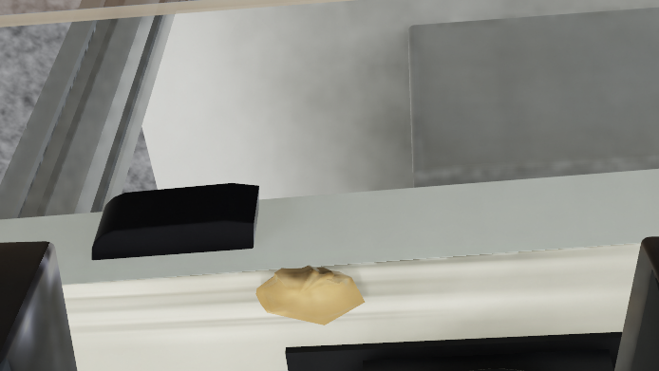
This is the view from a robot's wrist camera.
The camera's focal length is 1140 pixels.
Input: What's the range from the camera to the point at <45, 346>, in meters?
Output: 0.083 m.
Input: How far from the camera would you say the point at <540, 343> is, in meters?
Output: 0.395 m.
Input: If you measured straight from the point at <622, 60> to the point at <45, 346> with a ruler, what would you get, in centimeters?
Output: 59.8 cm.
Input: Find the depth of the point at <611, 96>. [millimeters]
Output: 618 mm.
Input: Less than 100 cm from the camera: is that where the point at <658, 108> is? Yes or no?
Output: Yes.
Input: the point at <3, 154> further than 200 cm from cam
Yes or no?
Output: No.
